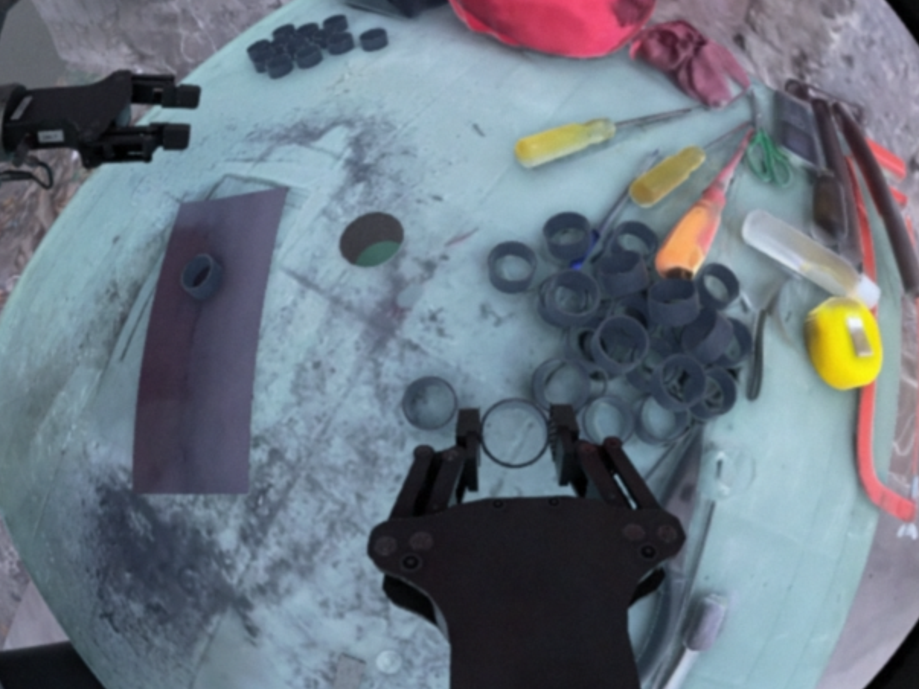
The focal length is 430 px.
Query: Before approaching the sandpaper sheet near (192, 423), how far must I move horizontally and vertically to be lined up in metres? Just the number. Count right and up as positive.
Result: -0.204, -0.040
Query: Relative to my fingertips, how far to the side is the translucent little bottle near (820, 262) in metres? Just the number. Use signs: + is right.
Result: +0.235
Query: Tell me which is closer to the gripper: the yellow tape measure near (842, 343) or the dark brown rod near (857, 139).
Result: yellow tape measure
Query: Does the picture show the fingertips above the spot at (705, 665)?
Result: yes
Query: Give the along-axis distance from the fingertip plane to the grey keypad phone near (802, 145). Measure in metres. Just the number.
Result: 0.225
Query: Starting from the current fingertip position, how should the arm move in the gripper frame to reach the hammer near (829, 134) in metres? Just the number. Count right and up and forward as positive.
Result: +0.339, +0.146, +0.224
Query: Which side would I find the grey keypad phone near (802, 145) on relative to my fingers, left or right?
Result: right
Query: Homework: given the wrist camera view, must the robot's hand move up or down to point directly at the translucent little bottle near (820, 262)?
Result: up
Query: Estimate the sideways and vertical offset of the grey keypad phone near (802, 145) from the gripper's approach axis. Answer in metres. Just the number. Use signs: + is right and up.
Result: +0.302, +0.126
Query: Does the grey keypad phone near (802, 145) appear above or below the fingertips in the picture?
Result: above
